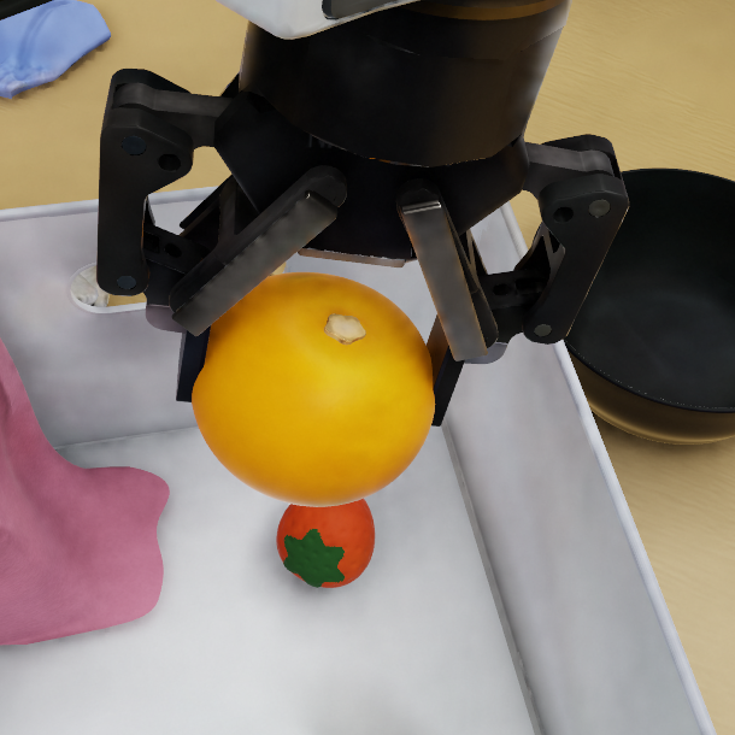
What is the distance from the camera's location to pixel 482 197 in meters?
0.349

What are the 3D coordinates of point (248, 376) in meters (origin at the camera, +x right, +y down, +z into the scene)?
(-0.034, 0.003, 0.380)

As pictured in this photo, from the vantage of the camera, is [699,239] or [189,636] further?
[699,239]

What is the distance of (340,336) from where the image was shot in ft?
1.271

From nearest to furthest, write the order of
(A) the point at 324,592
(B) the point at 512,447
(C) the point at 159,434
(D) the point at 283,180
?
1. (D) the point at 283,180
2. (B) the point at 512,447
3. (A) the point at 324,592
4. (C) the point at 159,434

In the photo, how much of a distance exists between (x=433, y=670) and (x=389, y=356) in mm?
259

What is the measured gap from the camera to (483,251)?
1.972 feet

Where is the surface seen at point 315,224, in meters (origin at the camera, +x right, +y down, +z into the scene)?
(-0.014, -0.037, 0.340)

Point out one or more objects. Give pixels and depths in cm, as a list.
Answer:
- orange fruit (362, 389): 38.2 cm

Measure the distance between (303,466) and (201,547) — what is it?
0.895 ft

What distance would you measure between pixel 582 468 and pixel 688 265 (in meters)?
0.286

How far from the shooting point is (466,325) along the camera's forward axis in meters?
0.371

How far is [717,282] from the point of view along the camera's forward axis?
751 mm

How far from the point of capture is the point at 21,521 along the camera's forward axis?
569mm

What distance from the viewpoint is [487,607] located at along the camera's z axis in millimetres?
627

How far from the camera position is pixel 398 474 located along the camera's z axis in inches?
15.85

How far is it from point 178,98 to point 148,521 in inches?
13.46

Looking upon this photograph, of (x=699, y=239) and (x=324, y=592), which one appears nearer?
(x=324, y=592)
